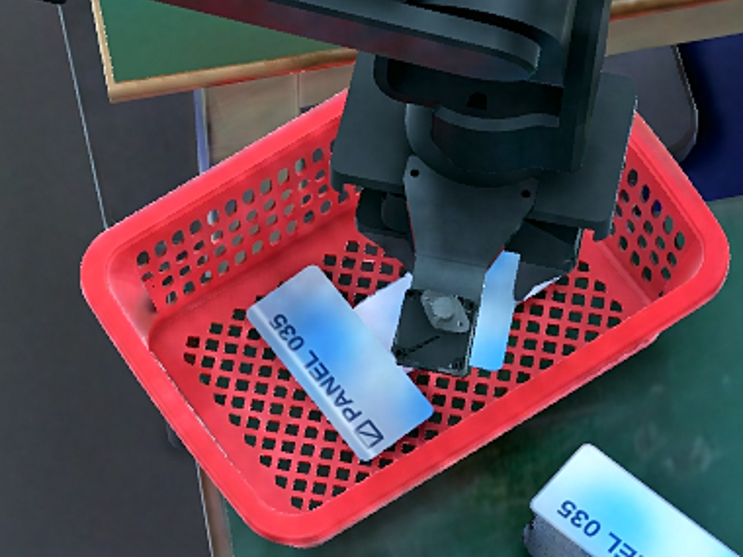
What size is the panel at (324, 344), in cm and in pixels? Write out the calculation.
Physical size ≈ 8.2 cm
Edge pixels: (279, 287), (400, 438)
Apparent size = √((400 − 279)² + (438 − 287)²) = 193 px
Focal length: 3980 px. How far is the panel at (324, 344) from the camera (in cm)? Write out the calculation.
Depth = focal length × physical size / apparent size = 3980 × 8.2 / 193 = 169.1 cm
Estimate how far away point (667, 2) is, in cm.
169.1
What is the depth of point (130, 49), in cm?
169.6
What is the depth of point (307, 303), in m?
1.613
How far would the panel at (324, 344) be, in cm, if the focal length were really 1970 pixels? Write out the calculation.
Depth = focal length × physical size / apparent size = 1970 × 8.2 / 193 = 83.7 cm
